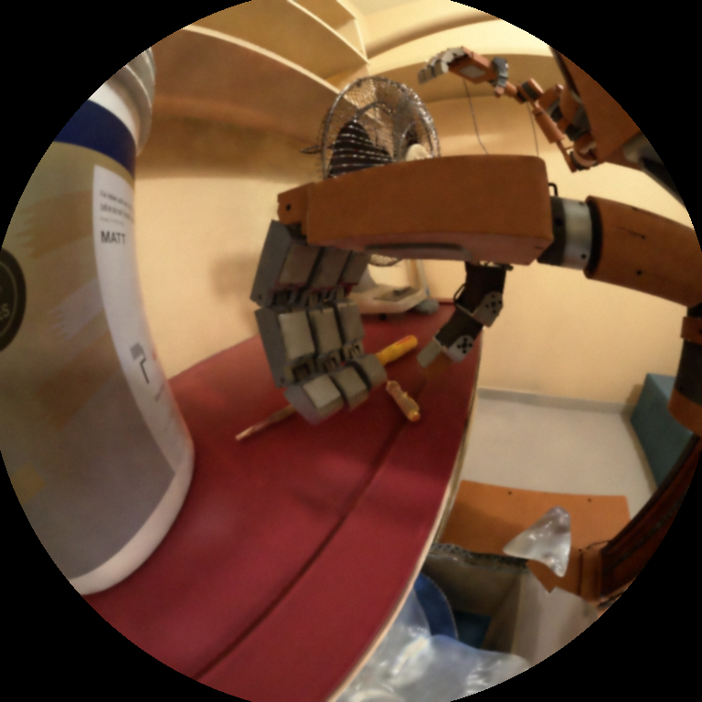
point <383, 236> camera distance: 0.11 m
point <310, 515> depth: 0.14 m
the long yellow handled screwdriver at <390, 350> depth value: 0.34 m
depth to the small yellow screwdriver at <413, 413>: 0.20 m
